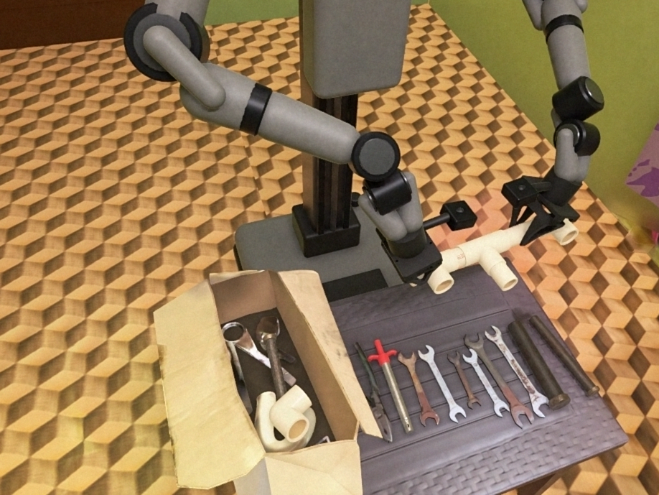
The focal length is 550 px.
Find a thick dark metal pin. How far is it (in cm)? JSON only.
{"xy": [543, 379], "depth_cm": 98.3}
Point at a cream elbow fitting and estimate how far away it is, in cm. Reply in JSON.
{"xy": [283, 409], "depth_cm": 78.9}
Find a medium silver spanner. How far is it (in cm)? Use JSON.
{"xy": [444, 390], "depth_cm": 98.0}
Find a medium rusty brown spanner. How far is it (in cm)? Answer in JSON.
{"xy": [423, 401], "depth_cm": 96.3}
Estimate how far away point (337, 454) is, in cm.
68.4
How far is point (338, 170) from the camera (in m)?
1.29
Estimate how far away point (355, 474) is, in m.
0.69
